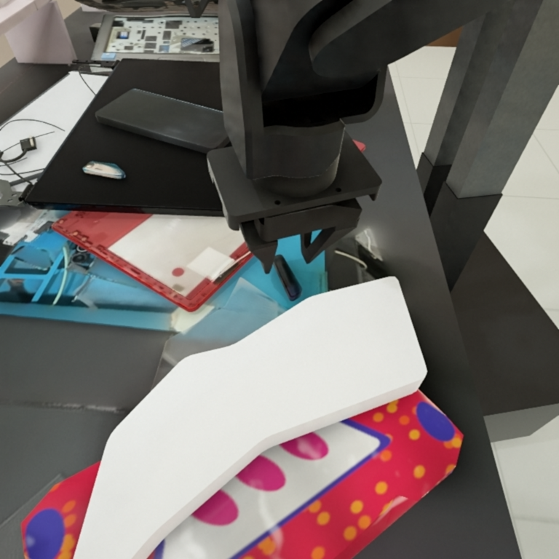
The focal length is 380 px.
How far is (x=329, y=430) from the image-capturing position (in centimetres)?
18.1

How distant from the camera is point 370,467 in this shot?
0.169 metres

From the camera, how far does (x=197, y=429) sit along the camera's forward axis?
6.33 inches

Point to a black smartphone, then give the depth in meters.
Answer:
(167, 125), 0.451 meters

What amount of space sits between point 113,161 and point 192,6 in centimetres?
33.4

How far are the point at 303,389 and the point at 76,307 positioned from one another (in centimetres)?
23.9

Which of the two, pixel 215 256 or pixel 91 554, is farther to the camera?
pixel 215 256

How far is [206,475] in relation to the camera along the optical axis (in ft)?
0.500

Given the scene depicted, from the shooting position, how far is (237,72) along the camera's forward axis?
0.173m

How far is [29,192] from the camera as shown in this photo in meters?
0.384

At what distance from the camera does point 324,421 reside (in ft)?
0.577

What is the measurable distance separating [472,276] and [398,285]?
34.14 inches

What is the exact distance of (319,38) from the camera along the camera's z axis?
0.125 m

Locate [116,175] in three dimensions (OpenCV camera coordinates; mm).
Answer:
(-168, -107, 396)

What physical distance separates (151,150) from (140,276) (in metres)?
0.173

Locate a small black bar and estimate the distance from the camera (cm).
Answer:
(295, 287), 33.1 cm

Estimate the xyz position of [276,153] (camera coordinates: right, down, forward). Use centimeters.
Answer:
(-0.2, -6.6, 20.1)

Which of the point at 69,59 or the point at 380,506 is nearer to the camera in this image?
the point at 380,506

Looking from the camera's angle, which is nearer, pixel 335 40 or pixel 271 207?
pixel 335 40
